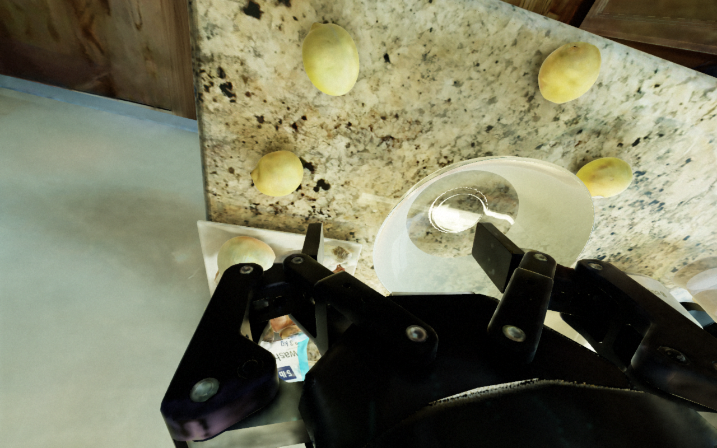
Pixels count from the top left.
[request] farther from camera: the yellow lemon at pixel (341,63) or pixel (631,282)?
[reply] the yellow lemon at pixel (341,63)
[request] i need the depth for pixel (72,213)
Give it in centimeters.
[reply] 75.8 centimeters
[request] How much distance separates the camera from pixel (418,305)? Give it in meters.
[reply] 0.093 meters
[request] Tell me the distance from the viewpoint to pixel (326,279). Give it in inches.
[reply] 3.7 inches
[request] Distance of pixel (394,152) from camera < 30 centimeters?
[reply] no
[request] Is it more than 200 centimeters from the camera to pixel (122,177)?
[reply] no
